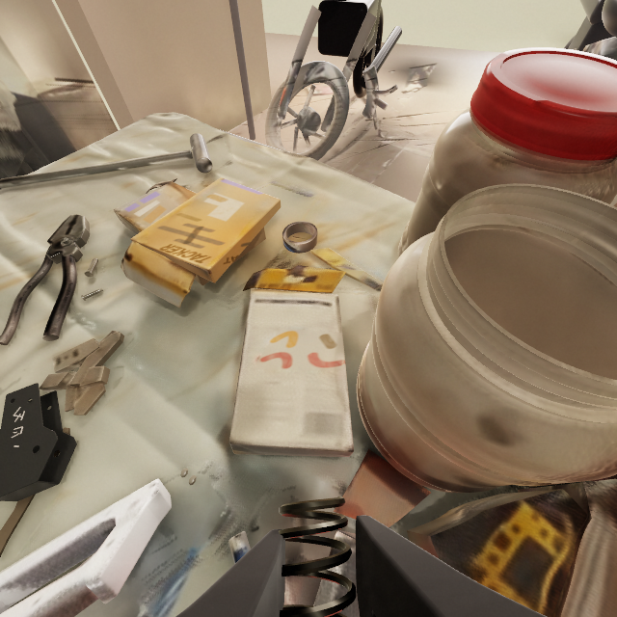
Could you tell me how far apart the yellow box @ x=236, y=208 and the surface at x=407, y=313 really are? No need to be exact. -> 31 cm
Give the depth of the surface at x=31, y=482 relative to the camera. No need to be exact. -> 24 cm
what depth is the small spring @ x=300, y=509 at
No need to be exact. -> 6 cm
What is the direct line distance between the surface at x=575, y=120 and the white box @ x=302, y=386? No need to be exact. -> 28 cm
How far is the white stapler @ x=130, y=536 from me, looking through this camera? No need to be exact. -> 21 cm
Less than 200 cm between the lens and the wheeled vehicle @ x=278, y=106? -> yep
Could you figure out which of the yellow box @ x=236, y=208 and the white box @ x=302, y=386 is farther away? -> the yellow box
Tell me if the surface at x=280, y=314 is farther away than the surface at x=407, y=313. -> yep
